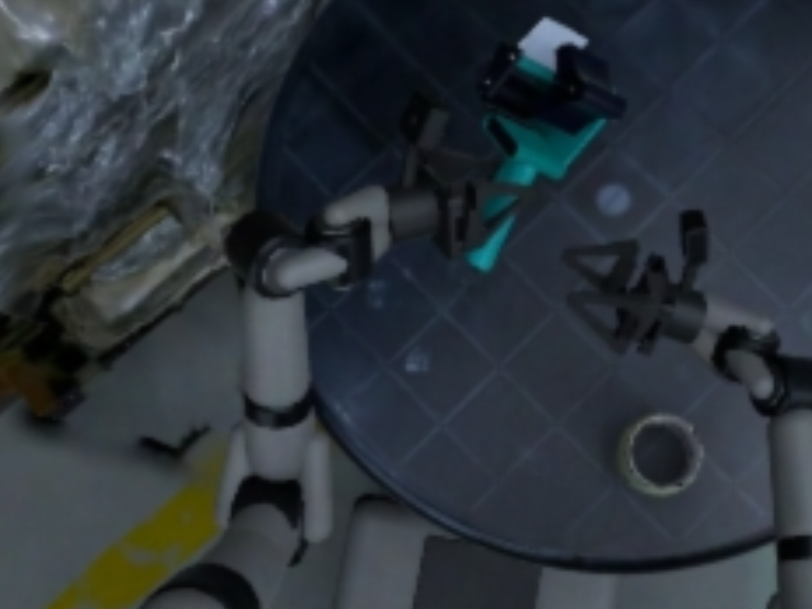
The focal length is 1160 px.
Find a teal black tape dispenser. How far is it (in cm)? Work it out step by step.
Position in the image: (568, 110)
Opposite edges: (486, 133), (608, 67)
Apparent span = √((608 − 486)² + (133 − 67)²) = 139 px
Real span ≈ 13.0 cm
Depth = focal length × real span / apparent span = 1160 × 13.0 / 139 = 108.5 cm
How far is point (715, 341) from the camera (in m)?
1.19
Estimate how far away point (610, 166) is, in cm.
149.3
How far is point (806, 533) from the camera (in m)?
1.09
